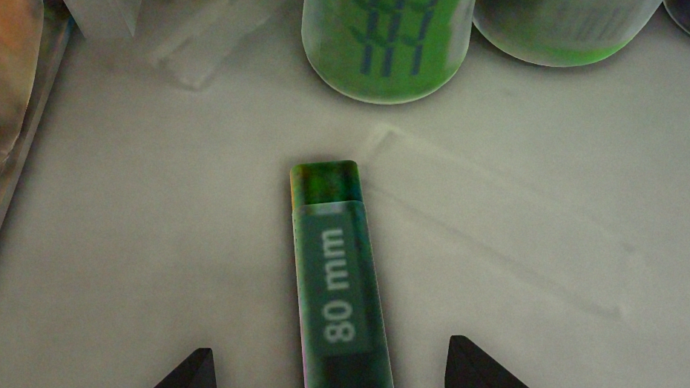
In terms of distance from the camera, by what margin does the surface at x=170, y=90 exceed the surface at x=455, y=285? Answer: Around 3.3 cm deeper.
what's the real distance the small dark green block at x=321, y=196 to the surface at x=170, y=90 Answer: approx 7.4 cm
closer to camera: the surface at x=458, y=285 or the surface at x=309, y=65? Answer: That's the surface at x=458, y=285.
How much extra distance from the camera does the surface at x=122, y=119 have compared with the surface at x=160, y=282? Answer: 2.8 cm.
